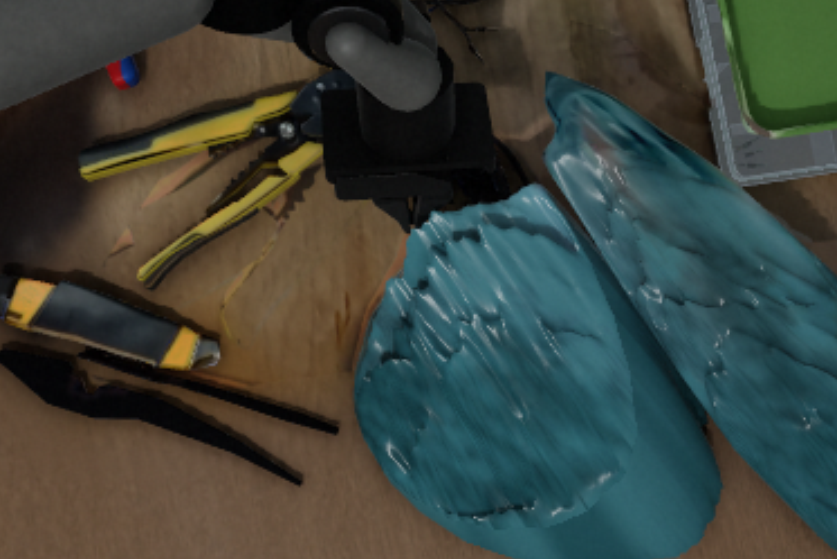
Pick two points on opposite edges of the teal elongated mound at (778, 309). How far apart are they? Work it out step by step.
Actual size ≈ 12.3 cm
Opposite edges: (693, 392), (825, 264)
Size in the image = √((825 - 693)² + (392 - 264)²) = 184 px
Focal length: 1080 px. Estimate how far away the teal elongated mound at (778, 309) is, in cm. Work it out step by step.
Distance = focal length · actual size / size in the image = 1080 · 12.3 / 184 = 72.2 cm
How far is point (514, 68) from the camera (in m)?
0.78
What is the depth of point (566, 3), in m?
0.78
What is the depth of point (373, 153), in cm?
64.3
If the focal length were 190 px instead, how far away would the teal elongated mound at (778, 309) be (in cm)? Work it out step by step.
Distance = focal length · actual size / size in the image = 190 · 12.3 / 184 = 12.7 cm
